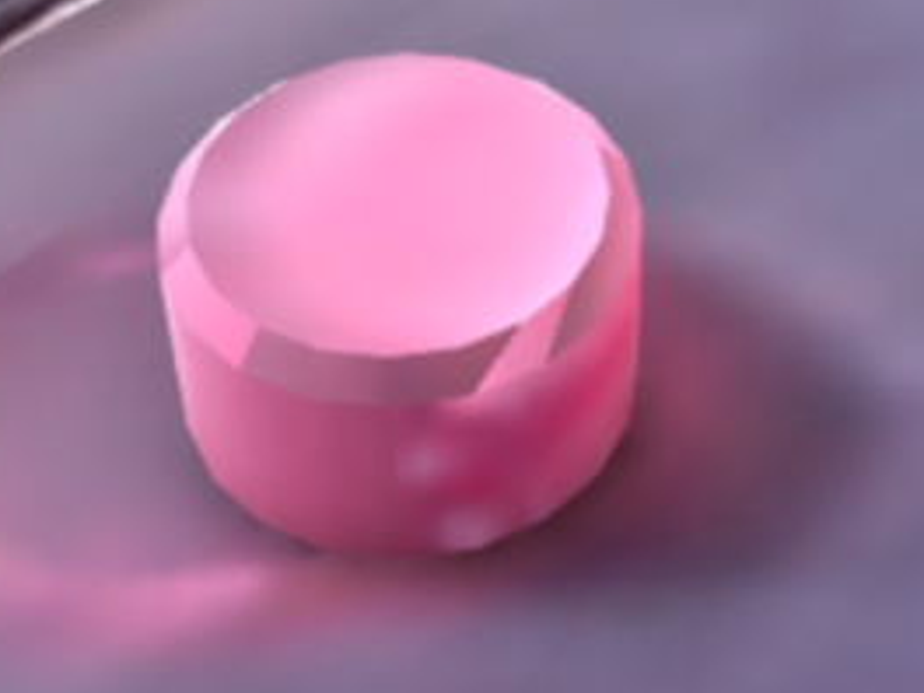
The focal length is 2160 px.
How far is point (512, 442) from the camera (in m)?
0.128
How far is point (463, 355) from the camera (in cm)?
12.3
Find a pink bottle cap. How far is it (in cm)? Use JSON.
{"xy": [337, 365], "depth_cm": 12.3}
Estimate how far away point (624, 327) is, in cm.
13.3
